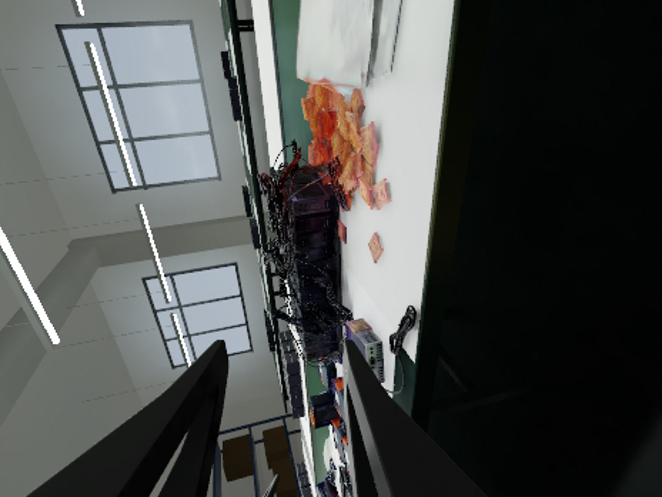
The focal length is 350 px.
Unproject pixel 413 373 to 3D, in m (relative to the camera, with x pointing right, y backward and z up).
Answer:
(0.102, -0.437, -0.157)

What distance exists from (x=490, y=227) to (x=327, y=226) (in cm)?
94.3

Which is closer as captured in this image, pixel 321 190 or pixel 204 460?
pixel 204 460

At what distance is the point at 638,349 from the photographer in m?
0.908

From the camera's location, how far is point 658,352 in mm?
866

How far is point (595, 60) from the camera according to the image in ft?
2.980

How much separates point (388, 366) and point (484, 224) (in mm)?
1039

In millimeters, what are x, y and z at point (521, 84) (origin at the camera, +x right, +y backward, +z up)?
(586, -1125, 503)

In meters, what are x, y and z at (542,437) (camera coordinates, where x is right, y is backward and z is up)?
(0.749, -1.256, -0.674)

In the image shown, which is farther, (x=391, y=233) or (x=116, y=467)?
(x=391, y=233)

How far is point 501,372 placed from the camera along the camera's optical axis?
141.4cm

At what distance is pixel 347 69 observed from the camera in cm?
42.8

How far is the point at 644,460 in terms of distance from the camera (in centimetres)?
93.3

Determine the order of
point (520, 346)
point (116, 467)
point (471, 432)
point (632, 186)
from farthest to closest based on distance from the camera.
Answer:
point (471, 432)
point (520, 346)
point (632, 186)
point (116, 467)

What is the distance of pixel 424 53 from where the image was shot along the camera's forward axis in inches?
12.18

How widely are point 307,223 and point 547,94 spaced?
881 mm

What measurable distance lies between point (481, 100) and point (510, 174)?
29.9 cm

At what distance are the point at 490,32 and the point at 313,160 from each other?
98.7 cm

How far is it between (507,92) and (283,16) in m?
0.773

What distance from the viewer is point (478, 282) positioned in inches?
57.69

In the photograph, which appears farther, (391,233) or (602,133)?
(602,133)

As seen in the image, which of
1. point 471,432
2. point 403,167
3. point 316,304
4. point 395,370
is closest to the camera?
point 403,167

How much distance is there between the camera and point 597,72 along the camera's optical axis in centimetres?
90.9
